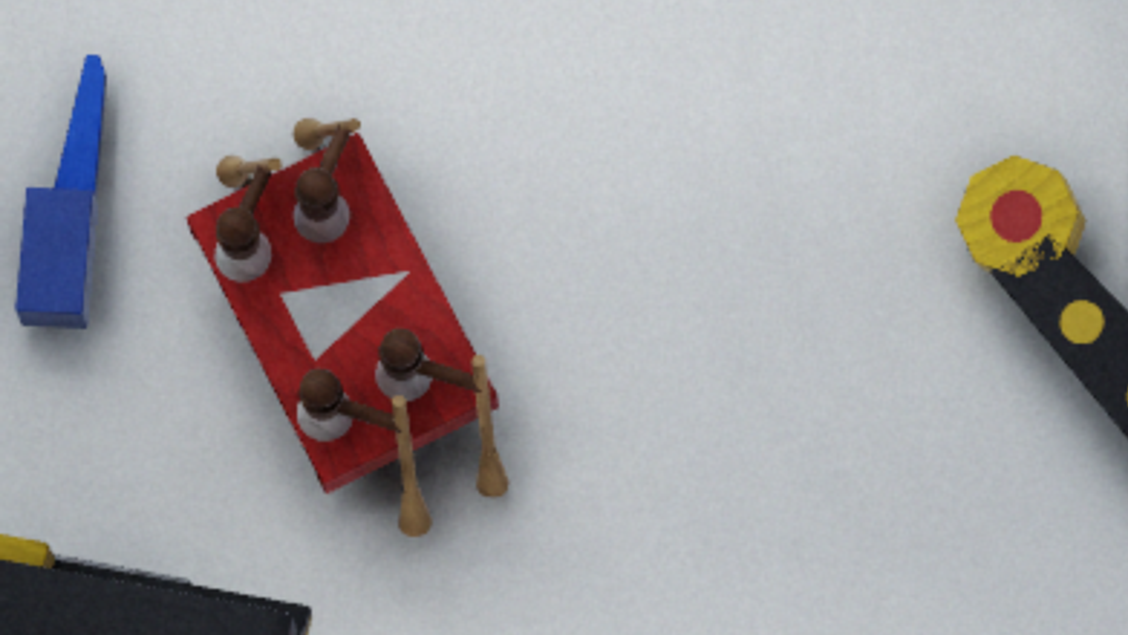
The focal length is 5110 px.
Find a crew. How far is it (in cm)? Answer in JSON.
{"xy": [373, 368], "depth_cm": 104.7}
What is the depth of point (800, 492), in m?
1.07
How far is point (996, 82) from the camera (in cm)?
109.4
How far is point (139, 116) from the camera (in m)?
1.09
